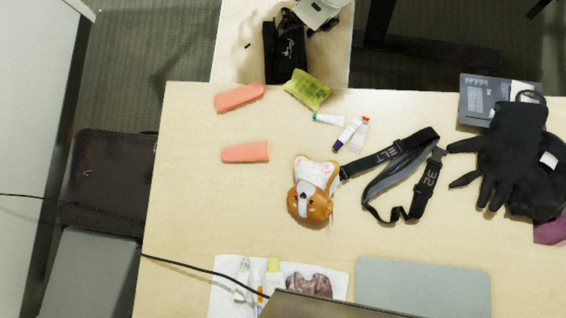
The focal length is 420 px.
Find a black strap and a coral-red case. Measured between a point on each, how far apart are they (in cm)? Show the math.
Black strap: pixel (408, 150), depth ≈ 87.7 cm
Coral-red case: pixel (242, 92), depth ≈ 95.6 cm
Difference across the image ≈ 37.0 cm
Depth difference = 95.6 - 87.7 = 7.9 cm
Total distance = sqrt(difference across the image^2 + depth difference^2) = sqrt(37.0^2 + 7.9^2) = 37.8 cm
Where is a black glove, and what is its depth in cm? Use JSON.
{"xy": [506, 148], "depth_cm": 81.5}
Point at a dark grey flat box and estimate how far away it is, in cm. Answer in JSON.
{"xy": [483, 88], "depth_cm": 88.6}
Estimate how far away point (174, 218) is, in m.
0.930
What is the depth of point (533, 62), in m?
1.614
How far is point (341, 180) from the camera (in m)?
0.862
